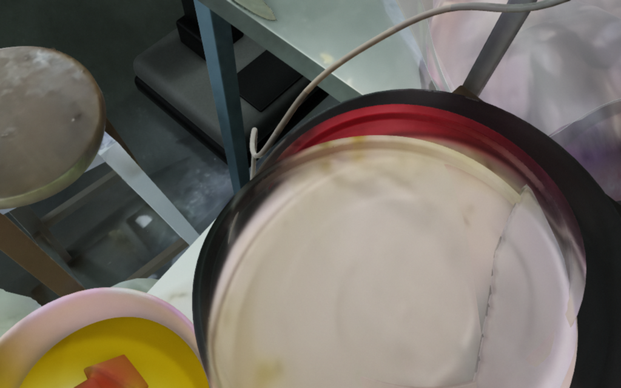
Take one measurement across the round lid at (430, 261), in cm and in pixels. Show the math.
Real size: about 23.3 cm
Edges: (197, 261), (564, 261)
Apparent size = 564 - 197 = 367 px
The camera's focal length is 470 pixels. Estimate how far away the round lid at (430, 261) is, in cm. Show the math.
Distance = focal length * real size / apparent size = 470 * 23.3 / 367 = 29.8 cm
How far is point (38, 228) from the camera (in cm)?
111.9
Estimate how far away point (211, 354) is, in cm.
27.1
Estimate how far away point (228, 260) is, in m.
0.30
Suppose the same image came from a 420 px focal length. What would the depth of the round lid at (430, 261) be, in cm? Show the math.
Distance = focal length * real size / apparent size = 420 * 23.3 / 367 = 26.7 cm
